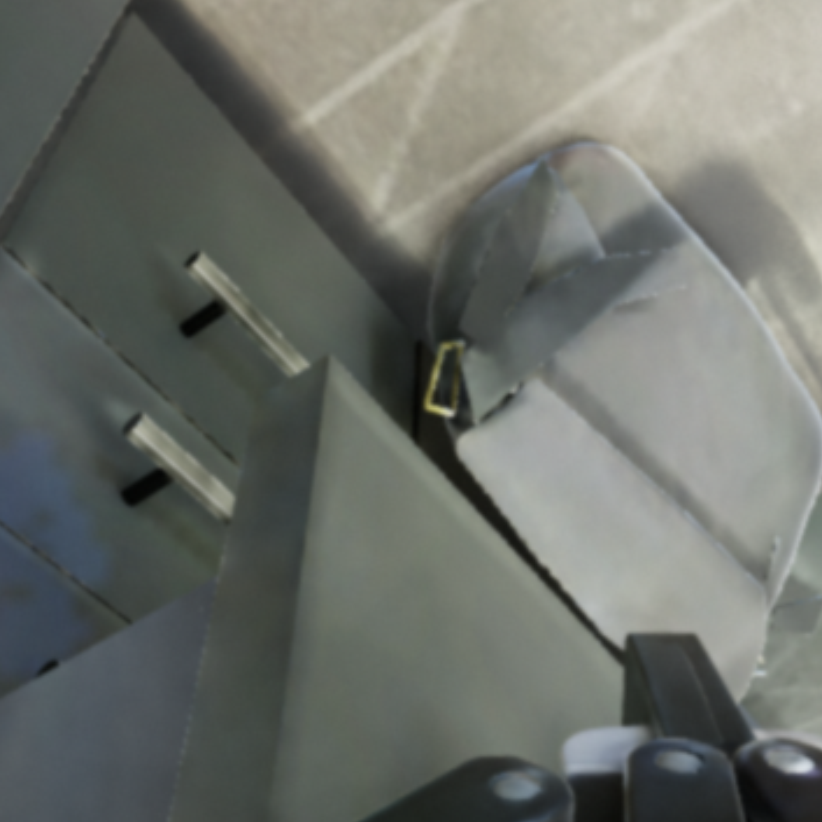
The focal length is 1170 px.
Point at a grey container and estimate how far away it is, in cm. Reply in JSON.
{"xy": [599, 327], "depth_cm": 84.9}
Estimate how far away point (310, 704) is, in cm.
17.4
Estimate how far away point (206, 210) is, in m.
0.71
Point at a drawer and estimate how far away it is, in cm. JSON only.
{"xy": [54, 471], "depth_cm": 49.3}
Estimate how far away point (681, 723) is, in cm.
14.1
